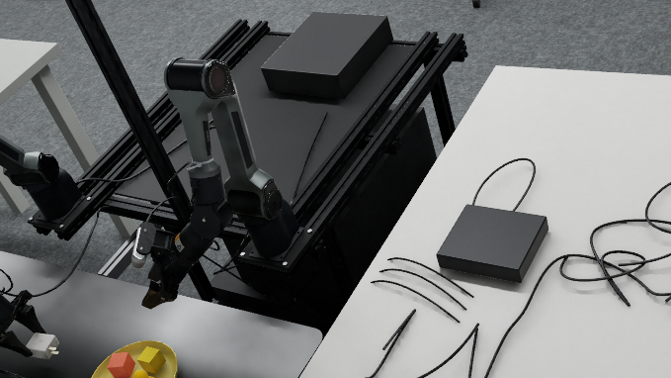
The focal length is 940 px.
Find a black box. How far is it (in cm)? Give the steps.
Pixel: (494, 255)
Opposite edges: (448, 233), (537, 250)
Size in the image = sqrt((537 - 448)^2 + (250 - 233)^2) = 91 px
Physical size ≈ 16.4 cm
Distance = focal length * physical size / size in the image = 940 * 16.4 / 91 = 169.4 cm
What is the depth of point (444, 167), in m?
1.92
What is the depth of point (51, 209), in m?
2.10
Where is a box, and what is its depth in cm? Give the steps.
Pixel: (295, 67)
Opposite edges: (274, 52), (378, 57)
Size in the image = sqrt((378 - 274)^2 + (57 - 52)^2) = 104 px
Physical size ≈ 26.1 cm
Distance = focal length * physical size / size in the image = 940 * 26.1 / 104 = 235.9 cm
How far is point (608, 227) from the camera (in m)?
1.67
